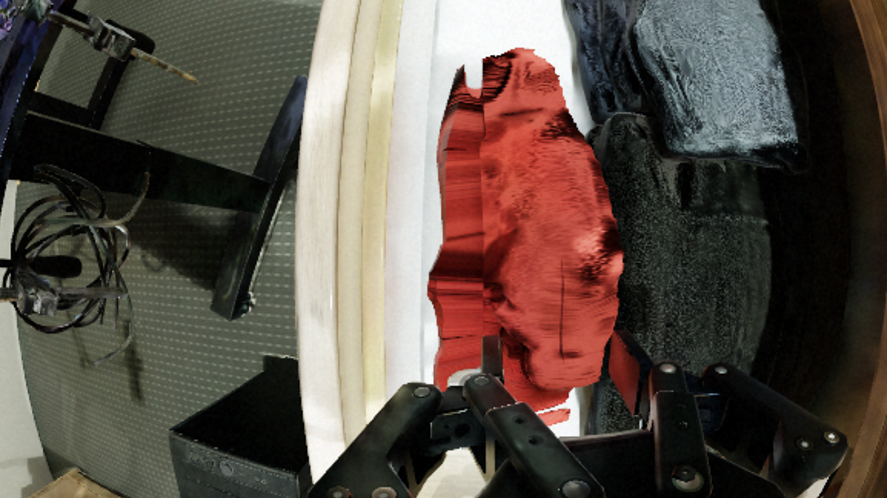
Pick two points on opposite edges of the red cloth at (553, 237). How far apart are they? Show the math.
Real size ≈ 12.2 cm
Opposite edges: (442, 230), (619, 242)
Apparent size = √((619 − 442)² + (242 − 230)²) = 177 px
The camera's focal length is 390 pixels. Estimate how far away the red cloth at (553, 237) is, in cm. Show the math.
Distance from the camera = focal length × real size / apparent size = 390 × 12.2 / 177 = 26.9 cm
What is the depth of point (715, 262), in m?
0.243
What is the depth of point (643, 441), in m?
0.088
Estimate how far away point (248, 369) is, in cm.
89.1
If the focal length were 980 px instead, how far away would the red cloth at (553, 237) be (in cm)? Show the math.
Distance from the camera = focal length × real size / apparent size = 980 × 12.2 / 177 = 67.5 cm
